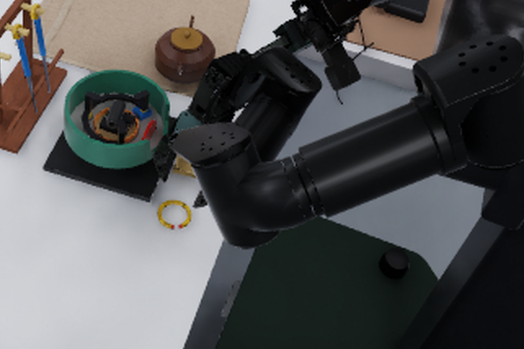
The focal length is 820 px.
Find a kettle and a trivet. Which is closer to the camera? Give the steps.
Kettle: at (183, 53), depth ≈ 152.7 cm
Trivet: at (92, 100), depth ≈ 138.2 cm
Comparison: 138.2 < 152.7
Closer: trivet
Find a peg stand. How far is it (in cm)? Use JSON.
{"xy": [12, 118], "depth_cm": 142.8}
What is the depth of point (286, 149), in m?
2.543
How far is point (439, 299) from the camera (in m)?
1.539
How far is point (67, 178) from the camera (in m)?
1.376
